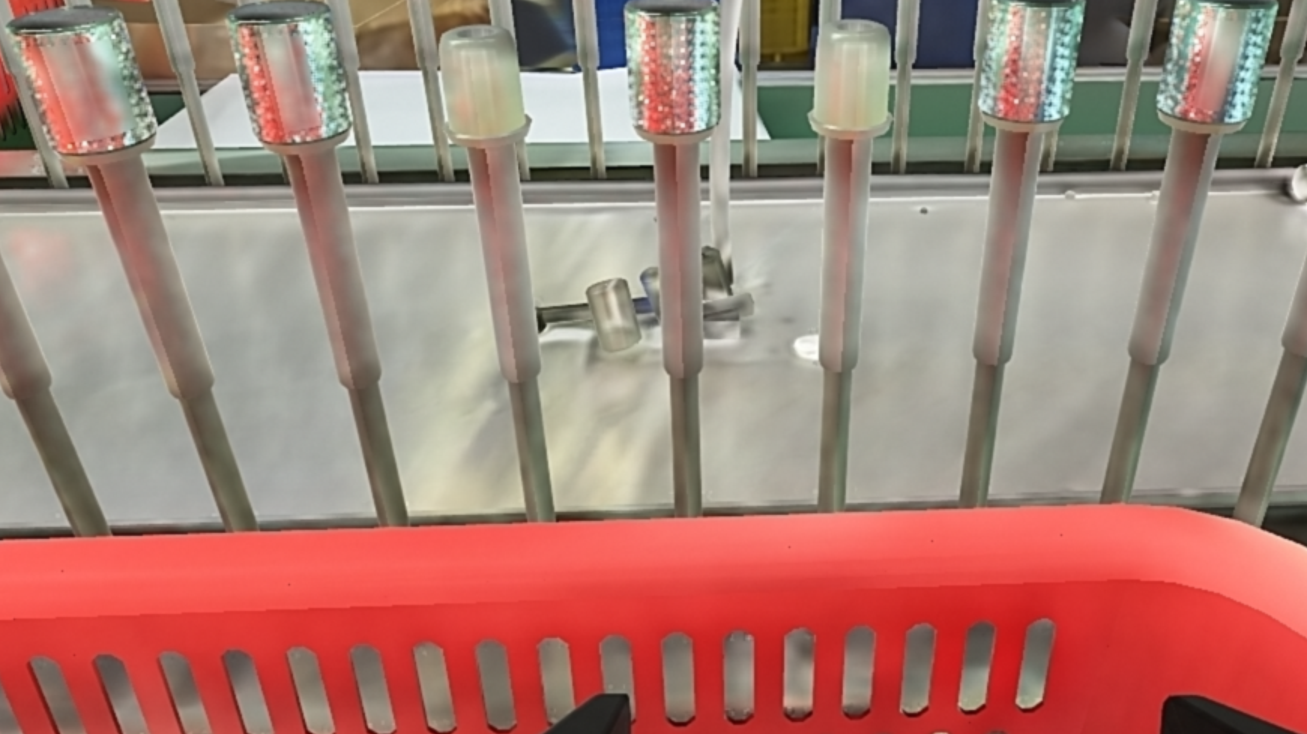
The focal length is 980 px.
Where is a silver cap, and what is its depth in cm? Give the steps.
Pixel: (65, 42)
Opposite edges: (59, 7), (106, 150)
Size in the image = √((106 - 59)² + (150 - 7)²) = 151 px
Real size ≈ 3.7 cm
Depth = focal length · real size / size in the image = 980 · 3.7 / 151 = 24.0 cm
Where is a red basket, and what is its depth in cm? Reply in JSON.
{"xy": [715, 577], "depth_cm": 21.0}
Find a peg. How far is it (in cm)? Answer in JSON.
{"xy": [479, 72], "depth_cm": 25.9}
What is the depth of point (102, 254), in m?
0.592
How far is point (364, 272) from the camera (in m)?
0.571
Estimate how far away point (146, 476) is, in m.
0.409
